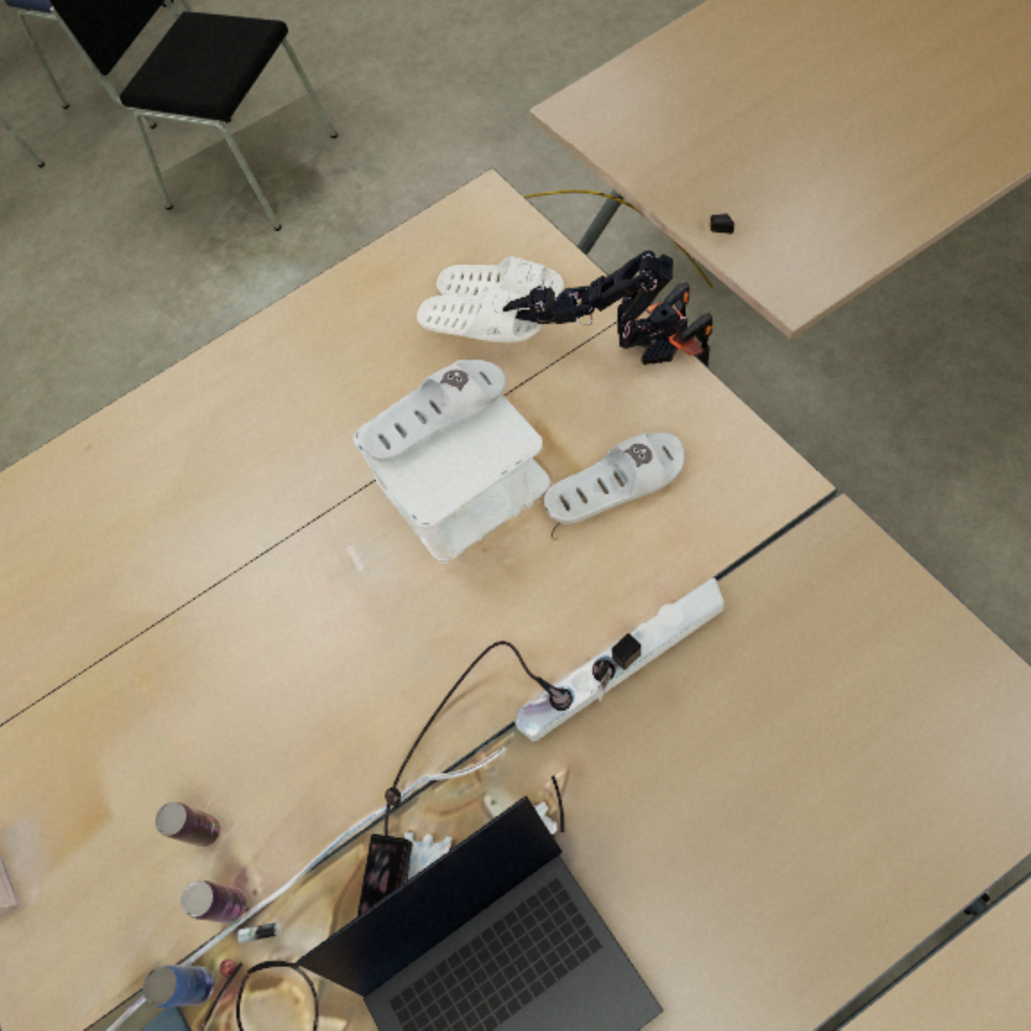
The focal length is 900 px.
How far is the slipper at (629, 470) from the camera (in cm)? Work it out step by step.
Actual size ≈ 27.6 cm
Opposite edges: (547, 512), (681, 445)
Size in the image = √((681 - 547)² + (512 - 445)²) = 150 px
Depth = focal length × actual size / size in the image = 900 × 27.6 / 150 = 165.6 cm
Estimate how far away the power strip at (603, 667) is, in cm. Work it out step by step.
Actual size ≈ 39.1 cm
Opposite edges: (515, 722), (721, 595)
Size in the image = √((721 - 515)² + (722 - 595)²) = 242 px
Depth = focal length × actual size / size in the image = 900 × 39.1 / 242 = 145.4 cm
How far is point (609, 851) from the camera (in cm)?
135.7
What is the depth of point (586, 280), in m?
1.873
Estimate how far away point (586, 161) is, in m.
2.045
